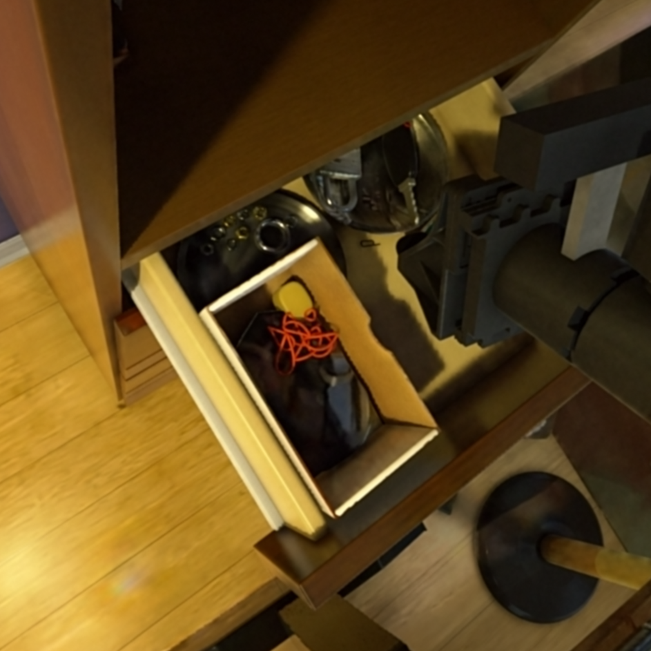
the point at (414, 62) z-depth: 39.1 cm
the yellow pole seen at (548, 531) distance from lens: 153.5 cm
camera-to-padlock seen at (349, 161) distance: 48.0 cm
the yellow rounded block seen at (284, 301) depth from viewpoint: 42.3 cm
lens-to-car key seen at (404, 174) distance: 47.7 cm
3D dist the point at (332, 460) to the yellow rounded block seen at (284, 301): 11.3 cm
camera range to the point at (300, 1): 37.4 cm
